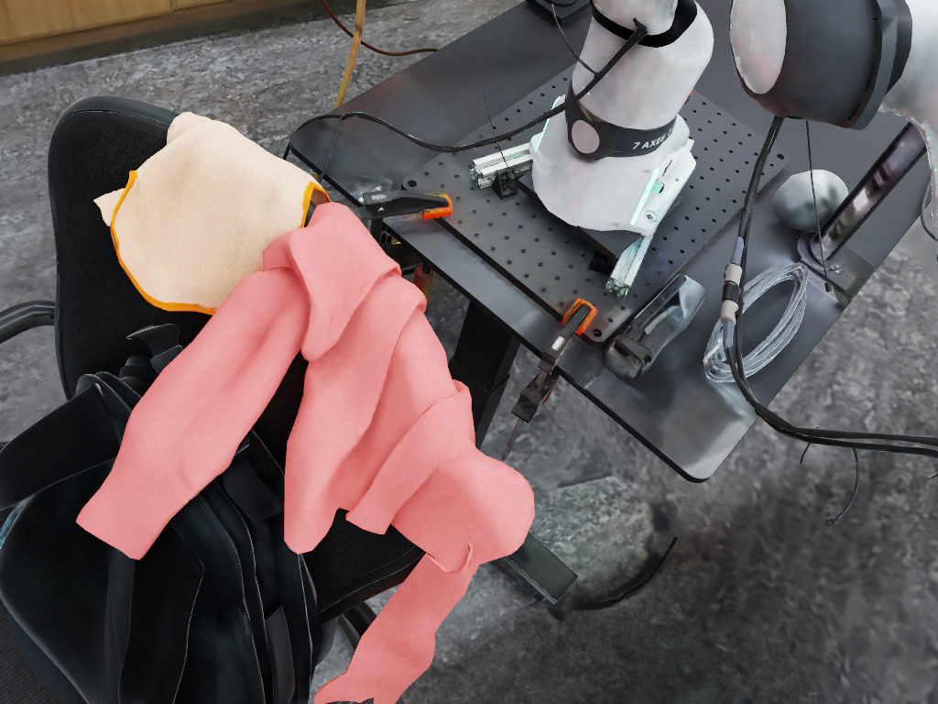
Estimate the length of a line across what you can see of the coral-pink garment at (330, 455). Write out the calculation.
Actual size ≈ 28.5 cm
Edge pixels: (187, 346), (478, 567)
Size in the image = √((478 − 187)² + (567 − 346)²) = 365 px
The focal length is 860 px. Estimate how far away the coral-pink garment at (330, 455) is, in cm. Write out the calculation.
Distance from the camera = focal length × actual size ÷ size in the image = 860 × 28.5 ÷ 365 = 67.2 cm
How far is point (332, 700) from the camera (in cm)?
76.5
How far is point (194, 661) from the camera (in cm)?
71.8
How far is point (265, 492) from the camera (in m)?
0.679
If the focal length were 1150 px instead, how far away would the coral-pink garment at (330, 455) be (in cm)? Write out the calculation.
Distance from the camera = focal length × actual size ÷ size in the image = 1150 × 28.5 ÷ 365 = 89.8 cm
